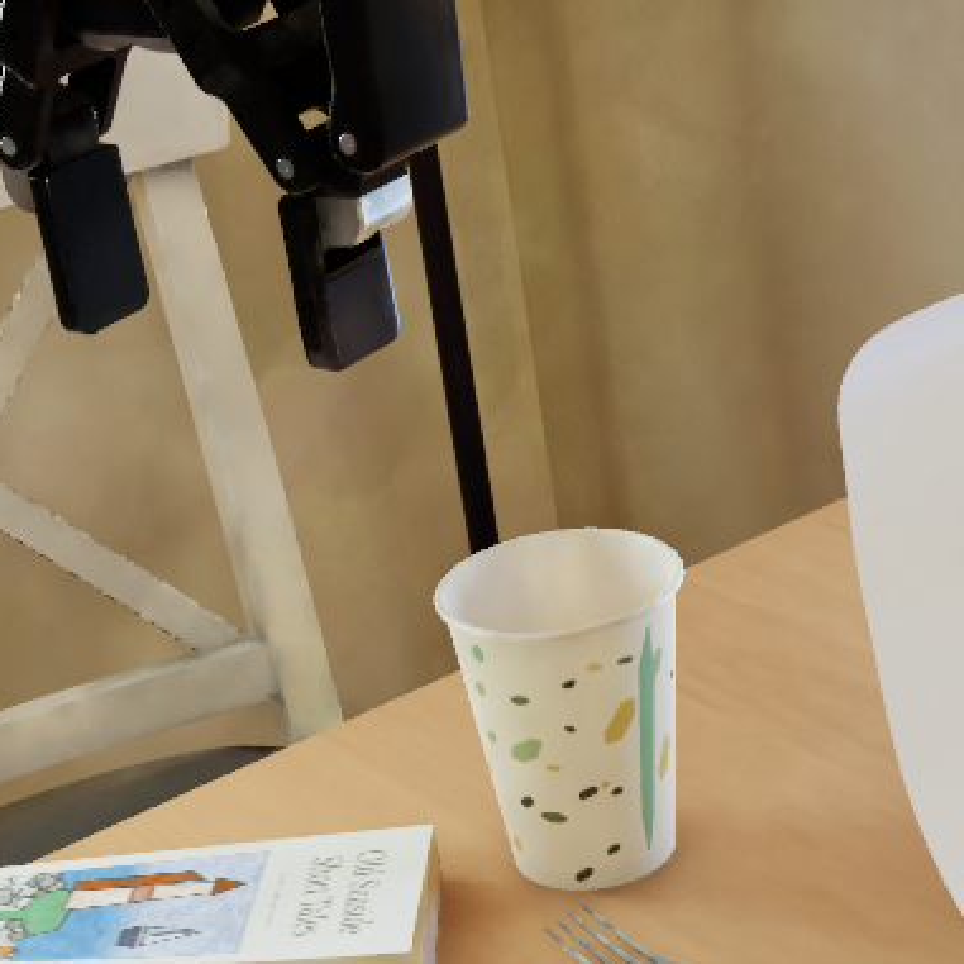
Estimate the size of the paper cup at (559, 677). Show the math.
True size ≈ 13.1 cm
Edges: (559, 531), (559, 888)
Size in the image = 888 - 531 = 357 px
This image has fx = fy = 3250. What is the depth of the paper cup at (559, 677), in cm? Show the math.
Distance = focal length × true size / size in the image = 3250 × 13.1 / 357 = 119.3 cm
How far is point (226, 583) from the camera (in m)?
2.187
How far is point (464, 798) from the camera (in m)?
1.258
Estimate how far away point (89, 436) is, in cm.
210.3
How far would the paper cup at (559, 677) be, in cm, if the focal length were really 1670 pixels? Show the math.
Distance = focal length × true size / size in the image = 1670 × 13.1 / 357 = 61.3 cm
